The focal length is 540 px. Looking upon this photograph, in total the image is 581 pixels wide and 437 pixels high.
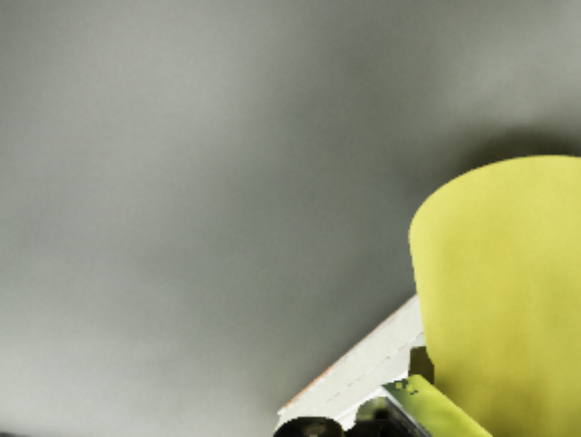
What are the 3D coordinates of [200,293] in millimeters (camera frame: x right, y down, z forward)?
(-37, 37, 271)

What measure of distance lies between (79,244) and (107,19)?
117 millimetres

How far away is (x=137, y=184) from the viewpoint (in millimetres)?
207

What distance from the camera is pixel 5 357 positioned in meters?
0.370

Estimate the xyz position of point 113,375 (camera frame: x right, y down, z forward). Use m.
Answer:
(-0.106, 0.105, 0.383)

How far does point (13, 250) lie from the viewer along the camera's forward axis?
0.257m

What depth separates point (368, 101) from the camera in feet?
0.516

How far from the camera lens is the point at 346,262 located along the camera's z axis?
0.758ft

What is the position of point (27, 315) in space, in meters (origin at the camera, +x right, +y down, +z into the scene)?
(-0.124, 0.052, 0.313)

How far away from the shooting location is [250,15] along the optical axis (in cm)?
14.3

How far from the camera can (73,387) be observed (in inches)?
16.22

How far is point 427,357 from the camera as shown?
14.3 centimetres

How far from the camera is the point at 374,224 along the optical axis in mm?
205

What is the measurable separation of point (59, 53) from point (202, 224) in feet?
0.252
